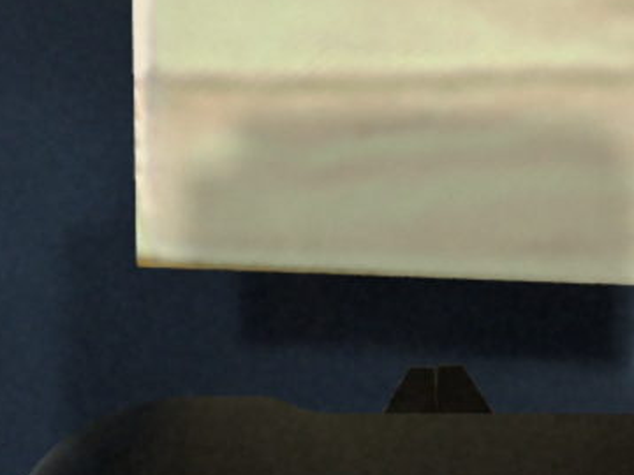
> tcp to the point at (393, 57) along the approach axis, how far
A rough figure will do. Tell me briefly.
Still 2 cm.
> In a straight line, how far is the point at (286, 30) from the fingertips? A rough figure will do. Tell me briefly.
Close to 6 cm.
> What planar move lines the claw up with the point at (469, 187), no forward motion? A rough figure will do. Tell me briefly.
0 cm to the right and 3 cm up.
> For alignment with the point at (393, 57), how should the TCP move sideways and vertically in the tool frame? A rough figure will do. Tell me briefly.
Slide 1 cm to the left and 5 cm up.
